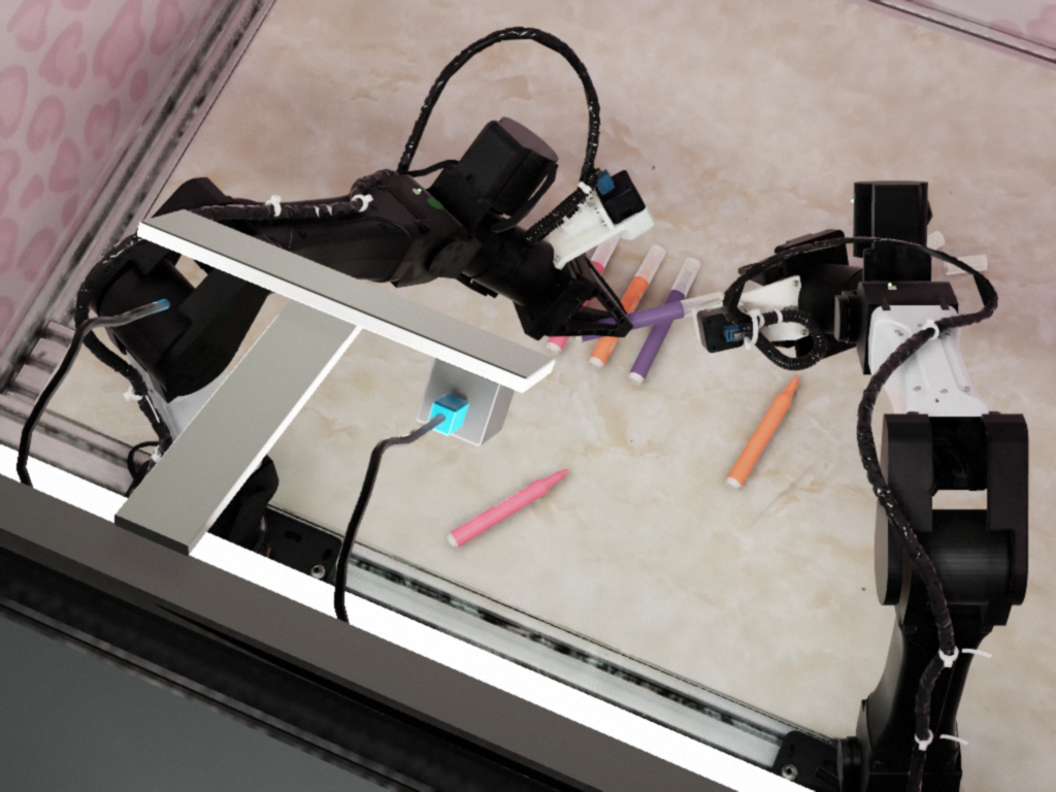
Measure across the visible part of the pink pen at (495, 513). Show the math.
Actual size: about 12.6 cm
Endpoints: (448, 543), (569, 469)
Size in pixels = sqrt((569 - 448)^2 + (543 - 469)^2) = 142 px
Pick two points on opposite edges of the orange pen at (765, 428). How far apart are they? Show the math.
Actual size: about 12.4 cm
Endpoints: (730, 488), (798, 375)
Size in pixels = sqrt((798 - 730)^2 + (488 - 375)^2) = 132 px
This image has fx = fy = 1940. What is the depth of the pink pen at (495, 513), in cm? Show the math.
Distance = focal length * actual size / size in pixels = 1940 * 12.6 / 142 = 172.1 cm
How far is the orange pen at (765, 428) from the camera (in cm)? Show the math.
Distance = focal length * actual size / size in pixels = 1940 * 12.4 / 132 = 182.2 cm
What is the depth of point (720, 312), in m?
1.56
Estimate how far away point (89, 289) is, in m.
1.29
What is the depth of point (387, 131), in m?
1.88
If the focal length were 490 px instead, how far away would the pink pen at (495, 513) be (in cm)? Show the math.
Distance = focal length * actual size / size in pixels = 490 * 12.6 / 142 = 43.5 cm
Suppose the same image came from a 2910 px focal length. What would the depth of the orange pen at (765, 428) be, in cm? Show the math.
Distance = focal length * actual size / size in pixels = 2910 * 12.4 / 132 = 273.4 cm
